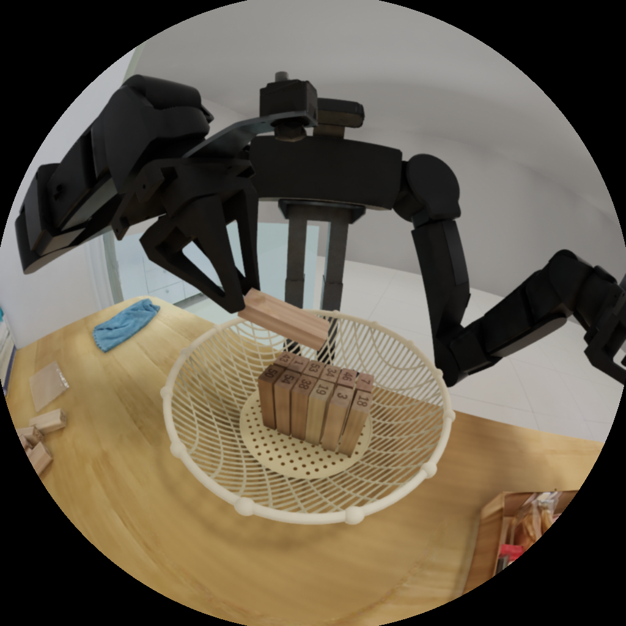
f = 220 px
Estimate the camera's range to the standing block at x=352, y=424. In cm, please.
15.2

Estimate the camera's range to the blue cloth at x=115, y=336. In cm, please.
28.4

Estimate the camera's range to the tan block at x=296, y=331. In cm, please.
15.3

